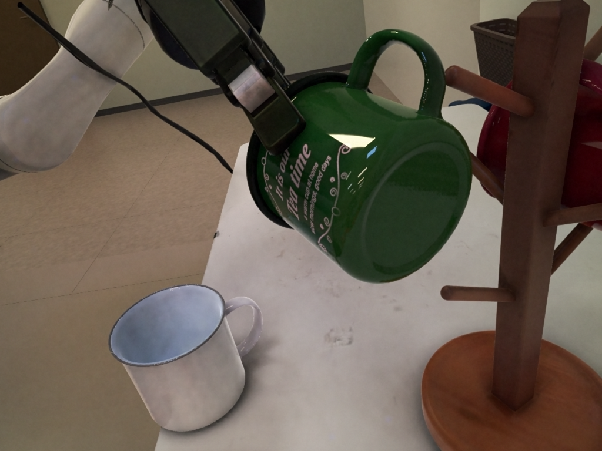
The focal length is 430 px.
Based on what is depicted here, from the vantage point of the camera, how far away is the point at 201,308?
1.480 feet

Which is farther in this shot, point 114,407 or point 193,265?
point 193,265

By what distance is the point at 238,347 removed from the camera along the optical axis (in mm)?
465

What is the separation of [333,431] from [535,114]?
11.87 inches

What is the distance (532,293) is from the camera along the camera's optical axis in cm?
28.4

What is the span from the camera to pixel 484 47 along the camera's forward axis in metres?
1.219

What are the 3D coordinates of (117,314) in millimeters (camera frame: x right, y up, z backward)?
(-624, -304, -1472)

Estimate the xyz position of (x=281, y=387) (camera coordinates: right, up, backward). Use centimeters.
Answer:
(-2.0, -16.2, -43.3)

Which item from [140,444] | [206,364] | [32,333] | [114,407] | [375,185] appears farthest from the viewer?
[32,333]

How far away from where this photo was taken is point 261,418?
1.332ft

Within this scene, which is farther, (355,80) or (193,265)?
(193,265)

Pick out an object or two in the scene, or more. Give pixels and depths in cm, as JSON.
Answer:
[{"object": "brown wooden mug stand", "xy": [487, 406], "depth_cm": 35.1}, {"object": "green mug", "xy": [400, 196], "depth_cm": 17.9}, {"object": "white mug", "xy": [164, 354], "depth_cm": 46.6}]

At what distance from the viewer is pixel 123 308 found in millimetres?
1495

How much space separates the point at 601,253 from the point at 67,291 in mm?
1703

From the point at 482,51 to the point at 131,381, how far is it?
136.0cm

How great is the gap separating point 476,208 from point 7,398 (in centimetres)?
133.7

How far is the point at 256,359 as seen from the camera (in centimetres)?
47.0

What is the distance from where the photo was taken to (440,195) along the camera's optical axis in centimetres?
19.4
